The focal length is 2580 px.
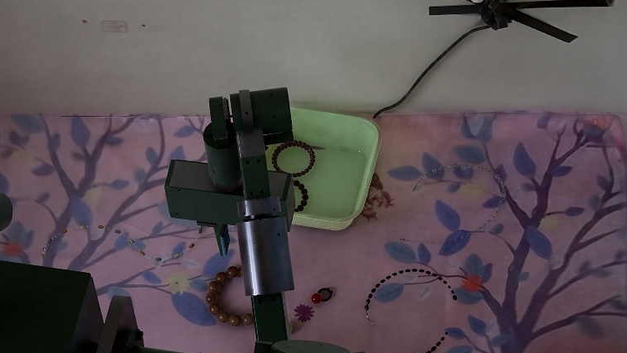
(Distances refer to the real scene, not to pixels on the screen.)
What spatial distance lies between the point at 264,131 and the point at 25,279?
0.483 m

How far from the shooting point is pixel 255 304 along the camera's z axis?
3.064 meters

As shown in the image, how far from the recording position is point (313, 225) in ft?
11.291

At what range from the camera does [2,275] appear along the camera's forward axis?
8.837 feet

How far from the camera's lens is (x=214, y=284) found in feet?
11.129

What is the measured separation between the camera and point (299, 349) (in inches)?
105.06

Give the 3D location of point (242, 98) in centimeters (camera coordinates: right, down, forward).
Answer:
(-8.5, -9.2, 306.7)

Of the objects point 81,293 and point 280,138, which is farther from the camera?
point 280,138

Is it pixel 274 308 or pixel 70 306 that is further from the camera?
pixel 274 308

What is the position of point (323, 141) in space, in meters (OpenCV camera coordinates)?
(0.013, -0.048, 3.523)

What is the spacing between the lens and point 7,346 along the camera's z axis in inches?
104.14

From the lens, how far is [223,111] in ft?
10.054

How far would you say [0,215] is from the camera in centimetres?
253.4

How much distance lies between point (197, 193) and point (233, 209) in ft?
0.169

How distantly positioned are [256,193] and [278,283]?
11.0 cm

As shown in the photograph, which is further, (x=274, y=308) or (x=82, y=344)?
(x=274, y=308)

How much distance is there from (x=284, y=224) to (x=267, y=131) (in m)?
0.112
